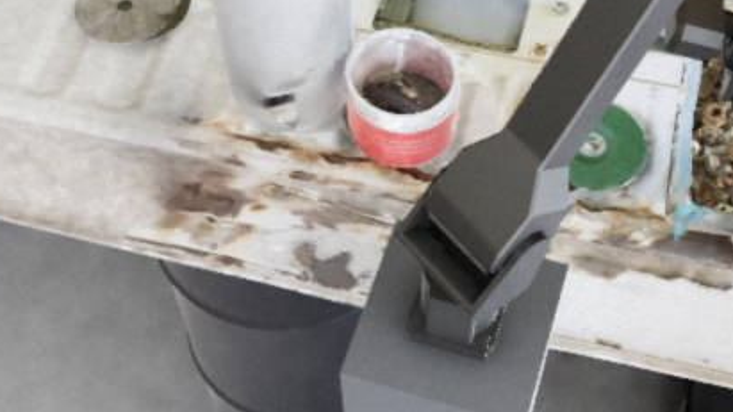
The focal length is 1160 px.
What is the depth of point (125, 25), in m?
1.151
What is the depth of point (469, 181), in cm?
75.2
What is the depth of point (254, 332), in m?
1.468
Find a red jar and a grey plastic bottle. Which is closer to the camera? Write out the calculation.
Red jar: pixel (391, 109), depth ~ 107.2 cm
Grey plastic bottle: pixel (307, 9), depth ~ 94.7 cm
Compare the depths: 94.7 < 107.2
Answer: grey plastic bottle
